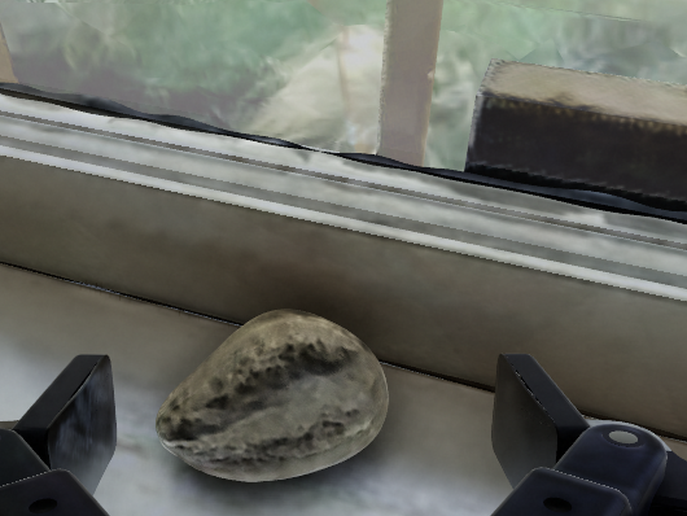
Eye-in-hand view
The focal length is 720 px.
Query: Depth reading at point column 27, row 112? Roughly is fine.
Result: about 22 centimeters
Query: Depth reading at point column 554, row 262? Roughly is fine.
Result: about 18 centimeters
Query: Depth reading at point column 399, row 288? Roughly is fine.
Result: about 20 centimeters
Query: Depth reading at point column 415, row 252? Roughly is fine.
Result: about 19 centimeters
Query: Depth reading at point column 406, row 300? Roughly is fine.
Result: about 20 centimeters
